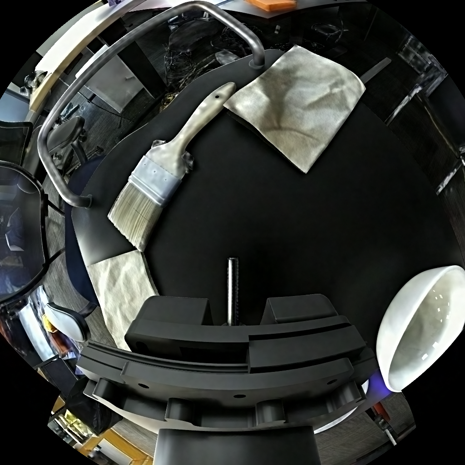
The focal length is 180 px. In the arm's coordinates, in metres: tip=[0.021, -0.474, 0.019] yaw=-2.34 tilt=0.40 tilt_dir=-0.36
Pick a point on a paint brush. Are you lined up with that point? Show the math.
Paint brush: at (151, 190)
Going straight down, the gripper lands at: (235, 318)
Error right in the picture: about -0.080 m
Error up in the picture: about 0.123 m
Picture right, in the arm's axes = (cos(yaw), sin(yaw)) = (cos(-2.34), sin(-2.34)) = (-0.696, -0.718)
Picture up, in the arm's axes = (-sin(yaw), cos(yaw)) = (0.718, -0.696)
Move = error right * picture right + error up * picture up = -0.080 * (-0.696, -0.718) + 0.123 * (0.718, -0.696) = (0.144, -0.028) m
Target = tip + move = (0.021, -0.474) + (0.144, -0.028) = (0.165, -0.502) m
Length of the move = sqrt(0.144^2 + (-0.028)^2) = 0.147 m
Lined up (within 0.02 m)? 0.147 >= 0.02, so no
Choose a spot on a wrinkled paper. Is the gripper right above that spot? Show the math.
Wrinkled paper: at (281, 103)
Going straight down, the gripper lands at: (235, 318)
Error right in the picture: about 0.047 m
Error up in the picture: about 0.214 m
Picture right, in the arm's axes = (cos(yaw), sin(yaw)) = (cos(-2.34), sin(-2.34)) = (-0.696, -0.718)
Picture up, in the arm's axes = (-sin(yaw), cos(yaw)) = (0.718, -0.696)
Move = error right * picture right + error up * picture up = 0.047 * (-0.696, -0.718) + 0.214 * (0.718, -0.696) = (0.121, -0.183) m
Target = tip + move = (0.021, -0.474) + (0.121, -0.183) = (0.142, -0.657) m
Length of the move = sqrt(0.121^2 + (-0.183)^2) = 0.219 m
Lined up (within 0.02 m)? 0.219 >= 0.02, so no
